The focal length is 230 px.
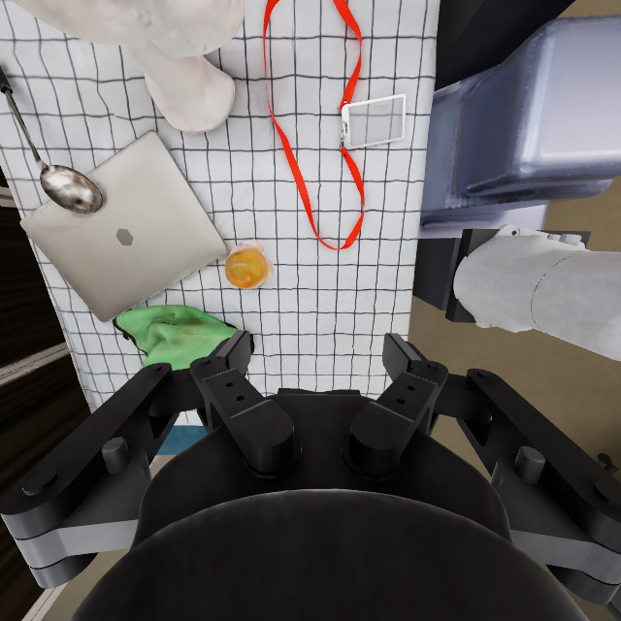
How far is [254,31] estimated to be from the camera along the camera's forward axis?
0.337 meters

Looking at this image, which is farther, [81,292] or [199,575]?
[81,292]

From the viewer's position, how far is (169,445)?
0.571 metres

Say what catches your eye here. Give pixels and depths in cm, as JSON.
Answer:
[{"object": "red lanyard", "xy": [301, 187], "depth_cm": 39.6}, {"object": "orange dome", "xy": [245, 269], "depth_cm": 38.4}, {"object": "grey laptop", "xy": [132, 259], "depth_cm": 42.1}, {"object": "silver ladle", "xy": [76, 192], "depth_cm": 38.0}, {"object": "card holder", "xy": [371, 131], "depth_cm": 36.8}]

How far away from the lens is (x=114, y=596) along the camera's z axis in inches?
0.91

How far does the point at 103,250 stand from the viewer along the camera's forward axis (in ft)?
1.368

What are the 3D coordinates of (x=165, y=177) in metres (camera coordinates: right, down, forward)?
(-0.240, -0.221, 0.382)

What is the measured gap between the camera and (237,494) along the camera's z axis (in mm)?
51

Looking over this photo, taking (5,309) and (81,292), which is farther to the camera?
(5,309)

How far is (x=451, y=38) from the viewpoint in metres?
0.454

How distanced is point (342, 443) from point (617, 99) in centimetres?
62.3

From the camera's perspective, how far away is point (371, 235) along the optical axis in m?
0.421

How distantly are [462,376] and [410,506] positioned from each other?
9.6 cm

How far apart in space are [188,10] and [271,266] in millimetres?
297

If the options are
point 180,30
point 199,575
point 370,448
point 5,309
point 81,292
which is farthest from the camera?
point 5,309

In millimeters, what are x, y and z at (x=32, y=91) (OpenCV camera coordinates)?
(-436, -343, 362)

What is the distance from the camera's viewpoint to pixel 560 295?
0.259m

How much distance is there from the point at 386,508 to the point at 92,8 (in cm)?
35.5
